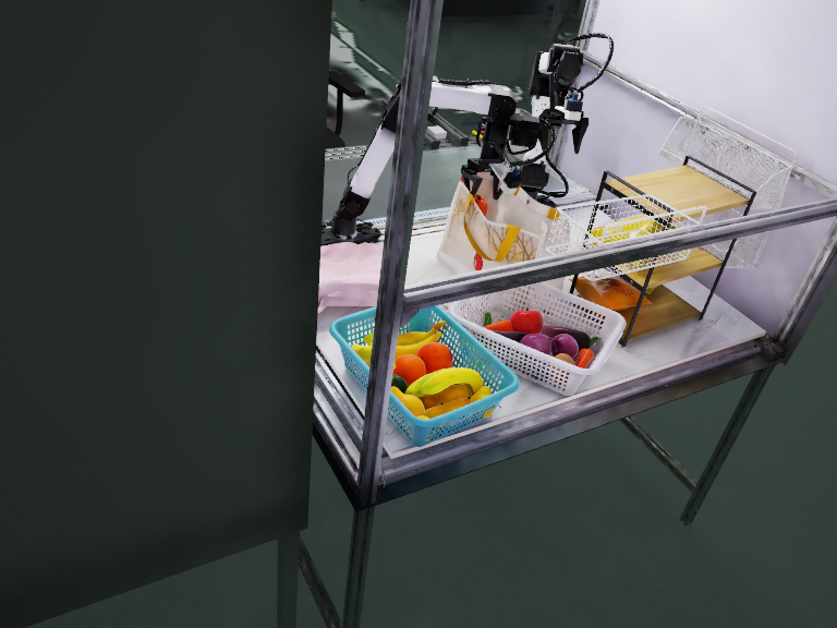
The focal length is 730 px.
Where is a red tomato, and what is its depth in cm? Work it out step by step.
Pixel: (533, 318)
Endpoints: (510, 321), (542, 321)
Span in the image = 542 − 510 = 32 px
True span ≈ 7.4 cm
Distance = focal length × true span / span in the image = 730 × 7.4 / 32 = 168.8 cm
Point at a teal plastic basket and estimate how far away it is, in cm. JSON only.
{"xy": [417, 432], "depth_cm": 135.3}
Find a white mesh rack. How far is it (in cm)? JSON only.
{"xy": [663, 149], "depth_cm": 192.9}
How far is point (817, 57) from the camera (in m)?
1.67
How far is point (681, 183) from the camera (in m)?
1.71
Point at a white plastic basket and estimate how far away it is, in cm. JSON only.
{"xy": [599, 358], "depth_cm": 152.1}
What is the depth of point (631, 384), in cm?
165.3
